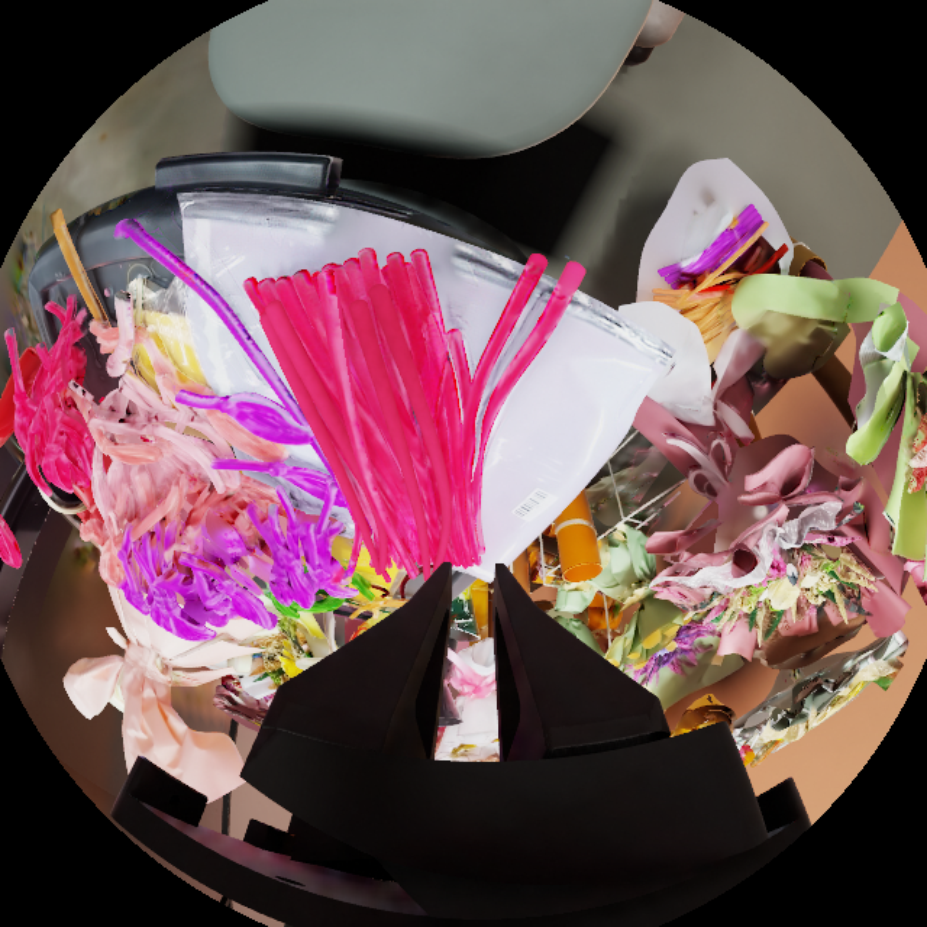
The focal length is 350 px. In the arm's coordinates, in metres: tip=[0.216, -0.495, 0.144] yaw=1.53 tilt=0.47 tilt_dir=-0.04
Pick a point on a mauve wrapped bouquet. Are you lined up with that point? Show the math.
Mauve wrapped bouquet: at (778, 575)
Where the gripper would land: (476, 396)
Error right in the picture ~ 0.387 m
Error up in the picture ~ -0.211 m
Picture right, in the arm's axes = (cos(yaw), sin(yaw)) = (cos(1.53), sin(1.53)) = (0.041, 0.999)
Picture up, in the arm's axes = (-sin(yaw), cos(yaw)) = (-0.999, 0.041)
Move = error right * picture right + error up * picture up = 0.387 * (0.041, 0.999) + (-0.211) * (-0.999, 0.041) = (0.227, 0.378) m
Goal = tip + move = (0.216, -0.495) + (0.227, 0.378) = (0.443, -0.117) m
Distance to move = sqrt(0.227**2 + 0.378**2) = 0.441 m
Lined up (within 0.02 m)? 0.441 >= 0.02, so no
